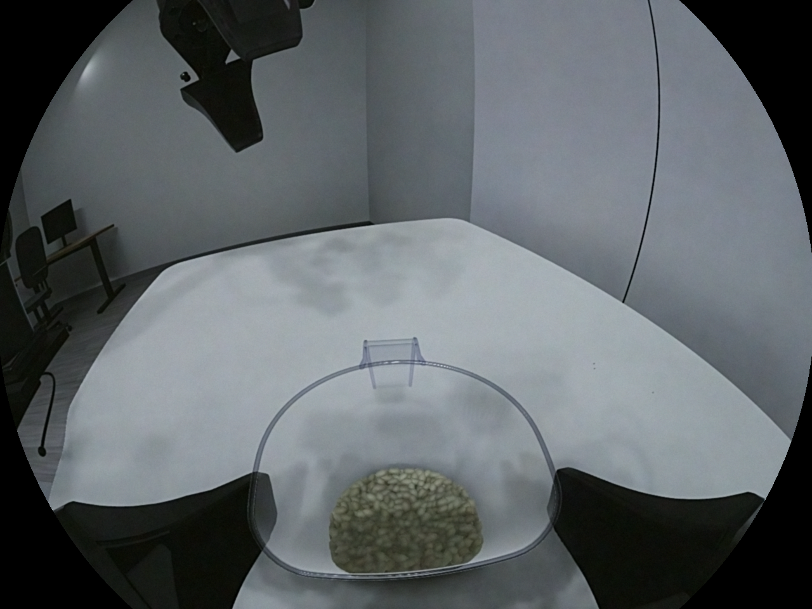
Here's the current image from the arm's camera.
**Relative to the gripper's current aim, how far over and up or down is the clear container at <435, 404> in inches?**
Right: 0.3 inches / up: 1.3 inches.

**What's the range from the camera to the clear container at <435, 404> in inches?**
3.6 inches.

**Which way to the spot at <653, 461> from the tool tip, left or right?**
Right.

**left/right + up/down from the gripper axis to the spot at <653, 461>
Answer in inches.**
Right: 5.8 inches / down: 1.1 inches.

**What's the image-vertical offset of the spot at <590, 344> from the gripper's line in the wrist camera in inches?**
Up: 1.4 inches.

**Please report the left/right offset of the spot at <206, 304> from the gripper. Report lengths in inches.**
Left: 9.1 inches.

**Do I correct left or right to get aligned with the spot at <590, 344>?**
Right.

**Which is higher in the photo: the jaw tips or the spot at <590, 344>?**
The spot at <590, 344>.

